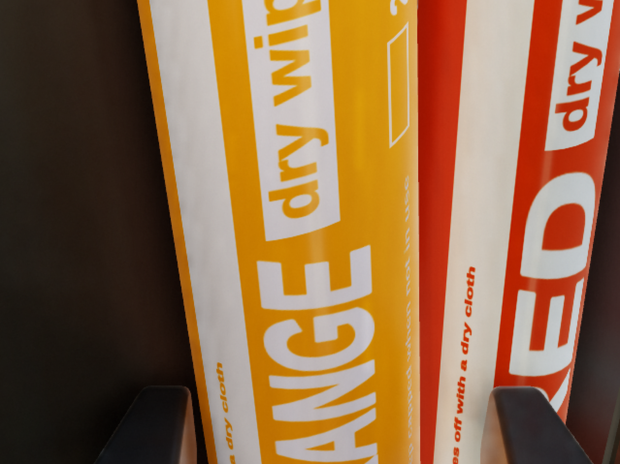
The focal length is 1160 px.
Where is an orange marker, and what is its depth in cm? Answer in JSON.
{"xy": [332, 189], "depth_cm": 8.2}
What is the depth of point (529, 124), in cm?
9.2
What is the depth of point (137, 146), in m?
0.09
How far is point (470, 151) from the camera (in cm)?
9.5
